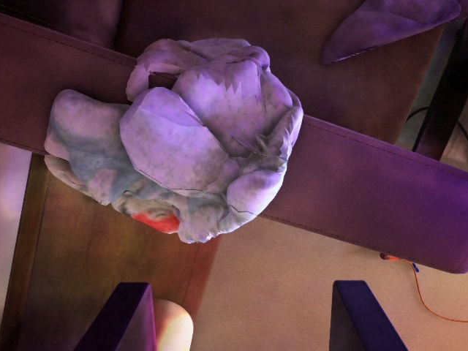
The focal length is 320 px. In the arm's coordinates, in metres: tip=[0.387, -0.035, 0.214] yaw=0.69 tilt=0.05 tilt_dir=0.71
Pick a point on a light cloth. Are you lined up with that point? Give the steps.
Light cloth: pixel (128, 156)
Going straight down, the gripper lands at: (235, 165)
Error right in the picture ≈ -0.088 m
Error up in the picture ≈ 0.005 m
Picture right, in the arm's axes = (cos(yaw), sin(yaw)) = (cos(0.69), sin(0.69)) = (0.771, 0.637)
Picture up, in the arm's axes = (-sin(yaw), cos(yaw)) = (-0.637, 0.771)
Move = error right * picture right + error up * picture up = -0.088 * (0.771, 0.637) + 0.005 * (-0.637, 0.771) = (-0.071, -0.052) m
Goal = tip + move = (0.387, -0.035) + (-0.071, -0.052) = (0.316, -0.087) m
Distance to move = sqrt((-0.071)^2 + (-0.052)^2) = 0.088 m
Lined up (within 0.02 m)? 0.088 >= 0.02, so no
